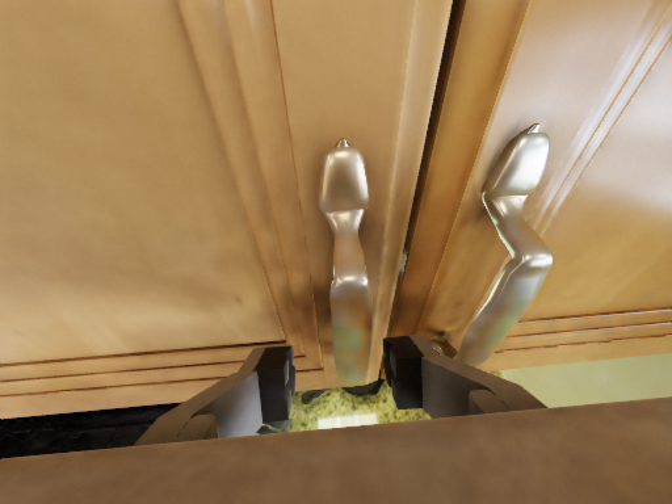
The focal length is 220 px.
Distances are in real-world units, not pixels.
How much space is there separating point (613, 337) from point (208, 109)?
0.250 metres

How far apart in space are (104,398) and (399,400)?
18.2cm

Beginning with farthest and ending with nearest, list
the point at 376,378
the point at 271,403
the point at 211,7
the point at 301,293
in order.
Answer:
the point at 376,378 > the point at 301,293 > the point at 271,403 > the point at 211,7

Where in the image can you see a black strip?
(16, 452)

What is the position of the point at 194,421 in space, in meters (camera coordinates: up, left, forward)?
(-0.038, 0.031, 0.048)

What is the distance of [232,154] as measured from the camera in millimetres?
62

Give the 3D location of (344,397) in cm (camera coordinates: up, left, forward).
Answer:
(-39.6, -2.3, 59.3)

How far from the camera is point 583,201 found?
3.34 inches

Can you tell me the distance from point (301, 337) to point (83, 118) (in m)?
0.112

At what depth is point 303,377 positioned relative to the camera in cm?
13.6

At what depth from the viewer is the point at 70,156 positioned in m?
0.062

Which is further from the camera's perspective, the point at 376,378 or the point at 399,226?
the point at 376,378

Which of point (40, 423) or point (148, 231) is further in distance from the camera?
point (40, 423)

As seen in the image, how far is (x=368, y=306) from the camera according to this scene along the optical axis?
0.062 metres

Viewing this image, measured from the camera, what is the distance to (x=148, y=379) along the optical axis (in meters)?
0.128

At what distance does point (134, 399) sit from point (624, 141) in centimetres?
26.7

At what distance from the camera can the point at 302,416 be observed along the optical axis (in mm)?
561

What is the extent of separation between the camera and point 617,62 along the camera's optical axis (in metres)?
0.051
